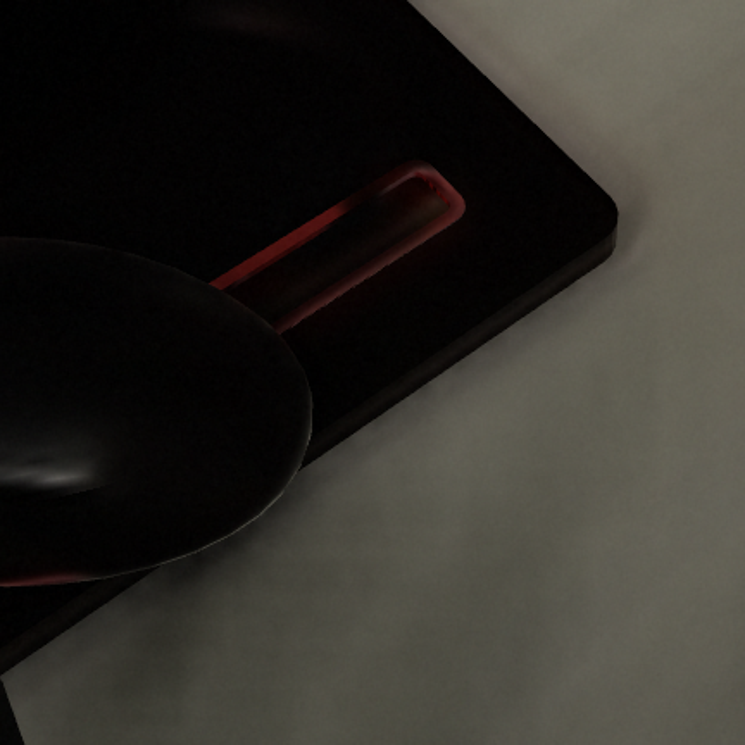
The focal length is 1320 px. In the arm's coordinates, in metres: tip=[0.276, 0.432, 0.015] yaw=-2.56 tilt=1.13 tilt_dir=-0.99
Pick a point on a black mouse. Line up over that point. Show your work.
Black mouse: at (4, 425)
Going straight down, the gripper lands: below the image
Gap right in the image ~ -0.077 m
Gap up in the image ~ 0.058 m
Image right, in the arm's axes = (cos(yaw), sin(yaw)) = (cos(-2.56), sin(-2.56)) = (-0.836, -0.549)
Image up, in the arm's axes = (-sin(yaw), cos(yaw)) = (0.549, -0.836)
Move = gap right * image right + gap up * image up = -0.077 * (-0.836, -0.549) + 0.058 * (0.549, -0.836) = (0.096, -0.006) m
New position = tip + move = (0.276, 0.432) + (0.096, -0.006) = (0.372, 0.426) m
Length of the move = sqrt(0.096**2 + (-0.006)**2) = 0.096 m
Lined up before the move (within 0.02 m)? 0.096 >= 0.02, so no
